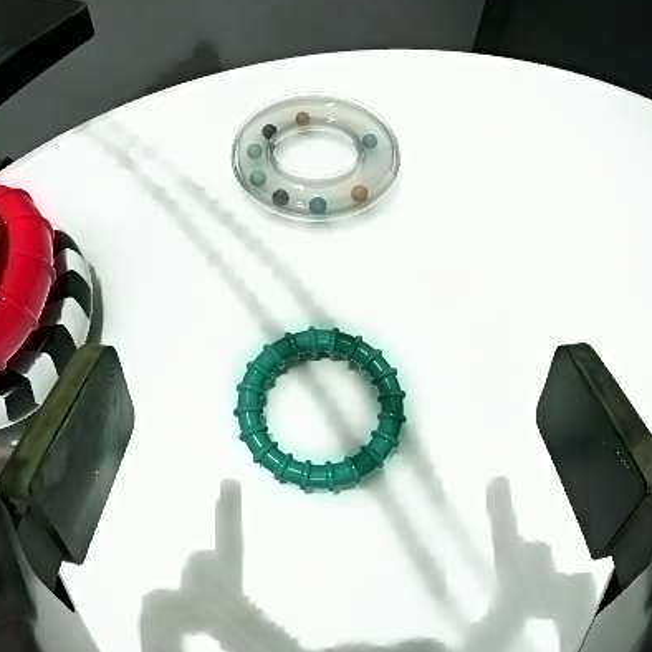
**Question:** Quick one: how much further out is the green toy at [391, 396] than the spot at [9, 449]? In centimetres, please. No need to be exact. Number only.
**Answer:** 11

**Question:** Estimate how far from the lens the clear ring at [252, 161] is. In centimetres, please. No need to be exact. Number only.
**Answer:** 21

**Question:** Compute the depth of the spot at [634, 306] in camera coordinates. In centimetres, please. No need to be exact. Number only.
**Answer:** 20

